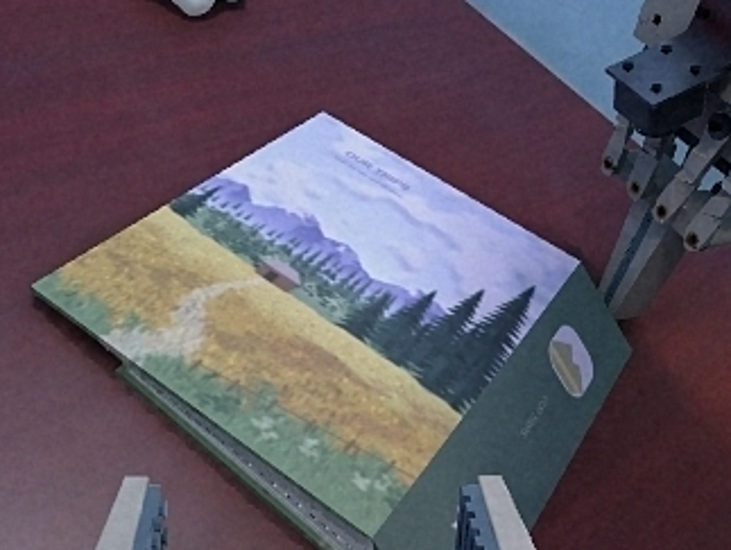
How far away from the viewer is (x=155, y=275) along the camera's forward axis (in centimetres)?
31.8

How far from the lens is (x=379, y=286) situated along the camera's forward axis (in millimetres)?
350

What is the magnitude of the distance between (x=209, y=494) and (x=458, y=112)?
29.1cm

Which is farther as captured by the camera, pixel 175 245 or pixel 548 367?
pixel 548 367

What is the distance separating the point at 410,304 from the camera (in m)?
0.348

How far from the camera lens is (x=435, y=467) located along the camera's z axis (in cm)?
29.3

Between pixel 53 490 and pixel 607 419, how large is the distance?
0.733 ft

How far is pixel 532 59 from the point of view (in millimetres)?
581

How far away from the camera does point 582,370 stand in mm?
376

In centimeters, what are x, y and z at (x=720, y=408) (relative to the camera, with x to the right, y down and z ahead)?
(15.6, 5.9, 40.7)

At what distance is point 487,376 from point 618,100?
11.3 cm

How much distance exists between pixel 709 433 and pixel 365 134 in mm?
209

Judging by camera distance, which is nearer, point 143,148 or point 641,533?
point 641,533

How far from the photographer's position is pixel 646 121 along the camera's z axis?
0.328 metres

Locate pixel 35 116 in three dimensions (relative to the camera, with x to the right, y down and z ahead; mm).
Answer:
(-138, -66, 364)

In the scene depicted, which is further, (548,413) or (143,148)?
(143,148)

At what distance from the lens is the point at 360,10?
1.771ft
